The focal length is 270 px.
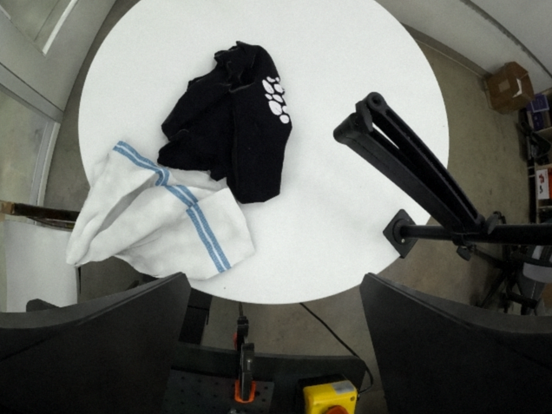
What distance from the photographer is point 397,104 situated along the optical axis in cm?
55.4

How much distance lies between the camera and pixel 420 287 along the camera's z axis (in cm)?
131.2

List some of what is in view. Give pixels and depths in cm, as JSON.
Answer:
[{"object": "yellow emergency stop box", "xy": [311, 412], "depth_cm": 30.1}, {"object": "white towel", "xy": [203, 243], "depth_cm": 44.7}]

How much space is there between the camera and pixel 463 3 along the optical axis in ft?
3.21

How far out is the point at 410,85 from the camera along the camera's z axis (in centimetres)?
56.7

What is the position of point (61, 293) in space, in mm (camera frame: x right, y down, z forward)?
(-722, 286, 650)

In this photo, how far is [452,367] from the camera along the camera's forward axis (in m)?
0.04

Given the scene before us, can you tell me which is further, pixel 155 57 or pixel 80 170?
pixel 80 170

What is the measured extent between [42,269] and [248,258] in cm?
79.1

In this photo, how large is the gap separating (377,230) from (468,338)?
51.4 cm

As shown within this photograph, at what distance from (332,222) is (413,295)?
1.467 ft

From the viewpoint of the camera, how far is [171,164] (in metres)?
0.45

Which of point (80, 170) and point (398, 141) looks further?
point (80, 170)

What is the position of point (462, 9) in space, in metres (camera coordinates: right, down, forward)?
(1.151, -1.238, 1.032)

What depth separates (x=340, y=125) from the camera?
312mm

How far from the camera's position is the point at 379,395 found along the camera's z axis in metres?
1.23

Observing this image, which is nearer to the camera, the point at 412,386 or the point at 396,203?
the point at 412,386

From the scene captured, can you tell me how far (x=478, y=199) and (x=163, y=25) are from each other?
1946 millimetres
